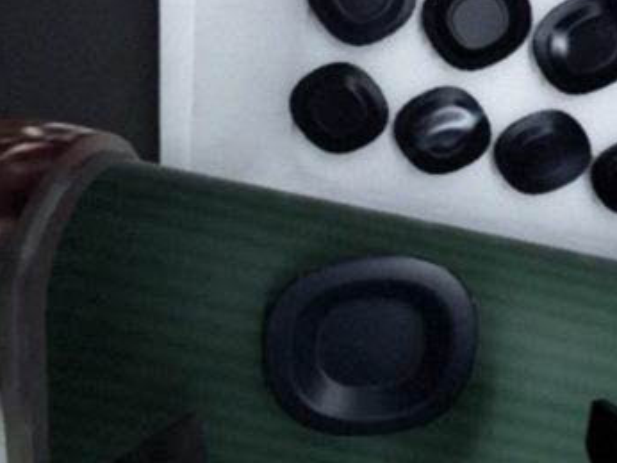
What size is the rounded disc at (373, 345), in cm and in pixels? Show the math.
Physical size ≈ 6.1 cm
Opposite edges: (266, 345), (476, 345)
Size in pixels = 476 - 266 = 210 px
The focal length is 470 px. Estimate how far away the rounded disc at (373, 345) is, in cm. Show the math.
Distance = focal length * physical size / size in pixels = 470 * 6.1 / 210 = 13.7 cm
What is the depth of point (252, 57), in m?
0.265
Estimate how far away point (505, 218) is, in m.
0.368
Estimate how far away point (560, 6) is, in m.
0.286
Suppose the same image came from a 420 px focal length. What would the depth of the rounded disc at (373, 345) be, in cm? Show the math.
Distance = focal length * physical size / size in pixels = 420 * 6.1 / 210 = 12.2 cm
